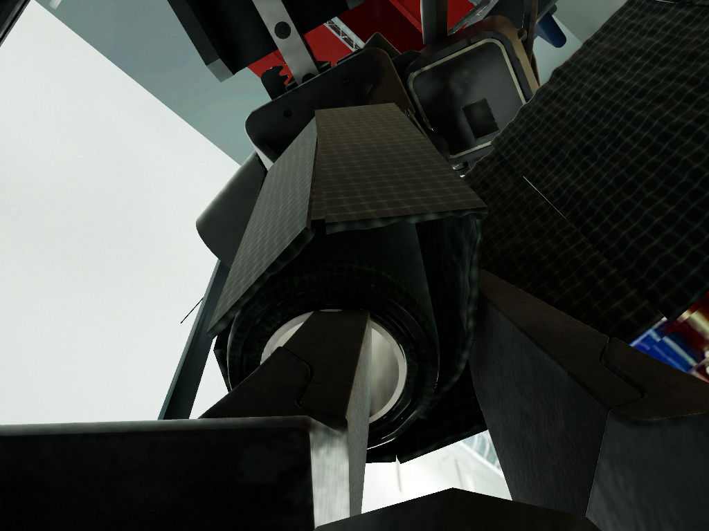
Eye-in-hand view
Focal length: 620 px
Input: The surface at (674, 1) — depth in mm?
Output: 150
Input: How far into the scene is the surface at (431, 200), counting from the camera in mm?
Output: 93
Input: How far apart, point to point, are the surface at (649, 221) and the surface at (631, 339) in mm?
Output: 26
